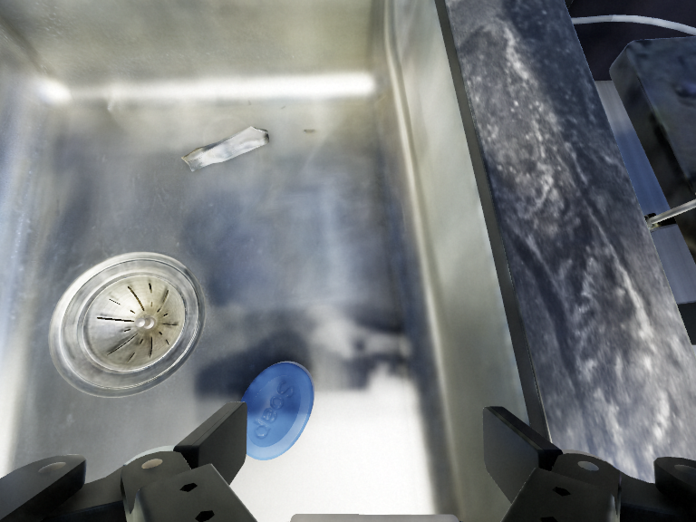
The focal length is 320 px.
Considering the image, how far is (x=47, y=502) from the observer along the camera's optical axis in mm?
62

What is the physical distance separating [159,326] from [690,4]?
1.75 m

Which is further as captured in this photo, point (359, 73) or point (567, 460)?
point (359, 73)

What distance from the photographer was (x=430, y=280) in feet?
0.93

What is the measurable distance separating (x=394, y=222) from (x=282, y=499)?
0.26m

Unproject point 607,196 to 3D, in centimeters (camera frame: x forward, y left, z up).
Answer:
(18.1, -15.1, 3.8)

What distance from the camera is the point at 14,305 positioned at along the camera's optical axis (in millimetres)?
287

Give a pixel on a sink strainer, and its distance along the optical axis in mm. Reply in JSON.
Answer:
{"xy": [122, 318], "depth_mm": 319}

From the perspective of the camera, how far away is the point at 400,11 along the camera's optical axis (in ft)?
0.96

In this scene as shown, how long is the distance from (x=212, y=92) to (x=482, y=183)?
12.52 inches

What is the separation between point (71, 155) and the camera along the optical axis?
0.34m

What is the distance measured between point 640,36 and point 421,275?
1536 mm

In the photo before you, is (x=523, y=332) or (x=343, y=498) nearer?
(x=523, y=332)

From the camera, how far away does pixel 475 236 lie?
199 millimetres

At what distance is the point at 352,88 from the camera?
36.7 centimetres

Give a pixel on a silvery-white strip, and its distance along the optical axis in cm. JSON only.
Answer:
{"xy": [201, 158], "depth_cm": 33.5}

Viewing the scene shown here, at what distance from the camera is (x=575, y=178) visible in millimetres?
183

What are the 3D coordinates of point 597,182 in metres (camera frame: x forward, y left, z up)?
(0.183, -0.147, 0.046)

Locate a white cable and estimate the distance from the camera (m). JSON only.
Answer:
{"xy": [574, 20], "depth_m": 0.526}

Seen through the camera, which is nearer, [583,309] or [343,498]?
[583,309]
